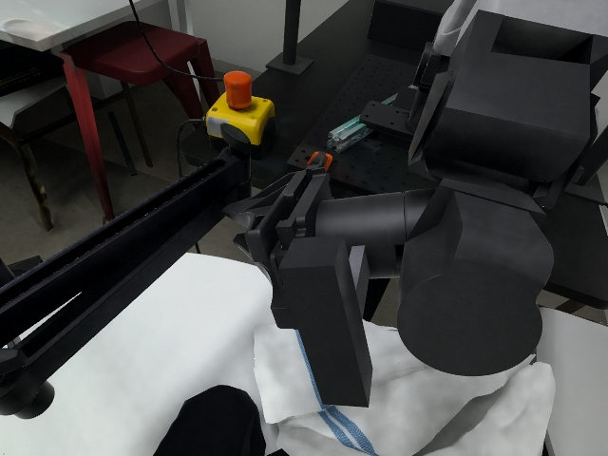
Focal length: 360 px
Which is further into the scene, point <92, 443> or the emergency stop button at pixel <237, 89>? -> emergency stop button at pixel <237, 89>
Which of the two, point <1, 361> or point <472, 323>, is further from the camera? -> point <1, 361>
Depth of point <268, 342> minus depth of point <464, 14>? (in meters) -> 0.070
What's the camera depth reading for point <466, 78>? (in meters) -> 0.178
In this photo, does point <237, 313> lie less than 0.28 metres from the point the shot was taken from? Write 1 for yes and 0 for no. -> 0
